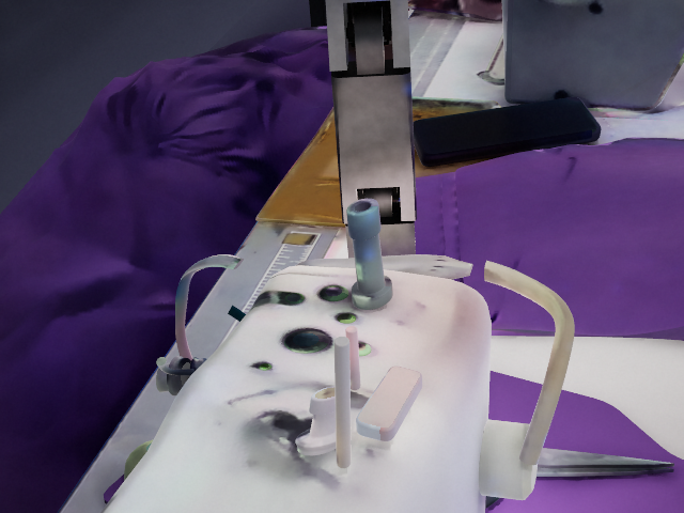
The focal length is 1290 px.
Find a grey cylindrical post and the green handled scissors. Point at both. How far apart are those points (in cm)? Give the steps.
Grey cylindrical post: at (368, 243), depth ≈ 47.9 cm
Green handled scissors: at (625, 467), depth ≈ 71.8 cm
Difference across the image ≈ 19.2 cm
Depth difference = 71.8 - 47.9 = 23.9 cm
Total distance = √(difference across the image² + depth difference²) = √(19.2² + 23.9²) = 30.7 cm
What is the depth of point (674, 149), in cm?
106.6
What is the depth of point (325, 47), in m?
1.60
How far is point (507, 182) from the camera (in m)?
1.01
